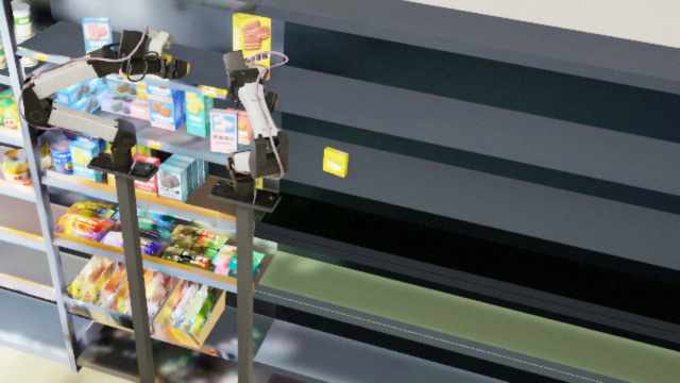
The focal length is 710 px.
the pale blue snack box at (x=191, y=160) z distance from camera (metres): 2.61
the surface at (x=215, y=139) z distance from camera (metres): 2.38
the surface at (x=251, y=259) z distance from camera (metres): 2.33
